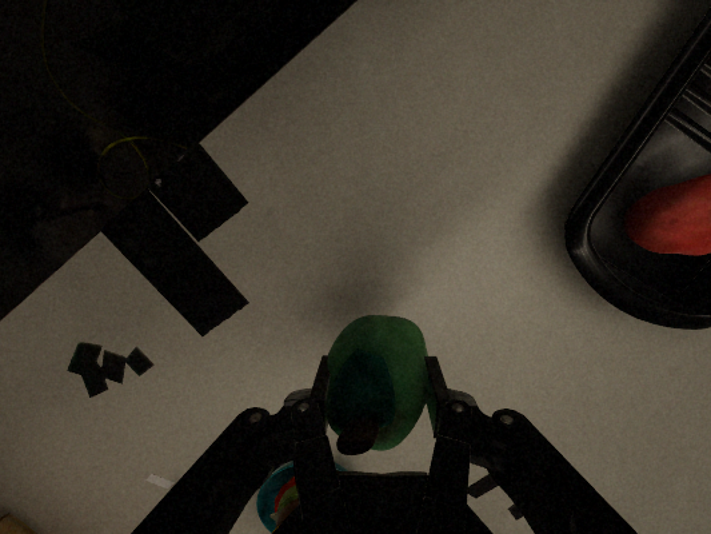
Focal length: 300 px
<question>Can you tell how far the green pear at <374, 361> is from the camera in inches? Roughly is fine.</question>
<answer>5 in</answer>
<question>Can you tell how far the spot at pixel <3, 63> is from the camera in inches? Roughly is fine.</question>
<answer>36 in</answer>
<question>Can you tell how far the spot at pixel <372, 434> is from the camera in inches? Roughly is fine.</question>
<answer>4 in</answer>
